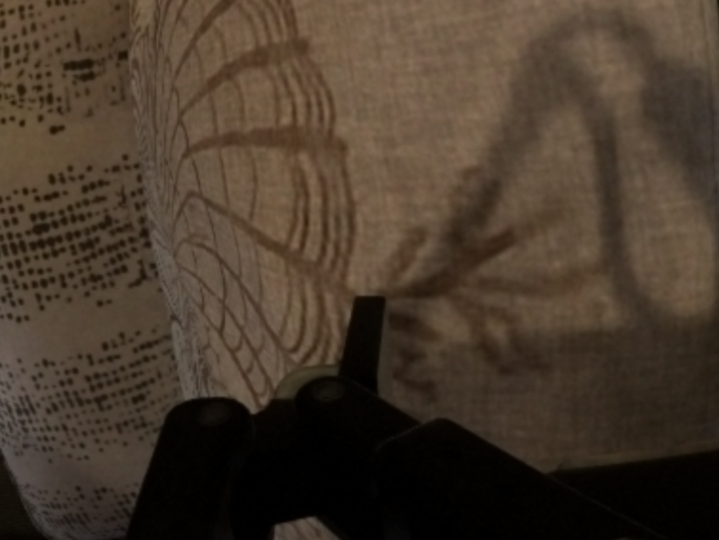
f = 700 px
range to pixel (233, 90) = 7.7 in
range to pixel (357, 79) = 6.4 in
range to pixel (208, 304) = 10.2 in
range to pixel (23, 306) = 17.4 in
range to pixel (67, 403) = 18.7 in
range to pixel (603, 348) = 5.8 in
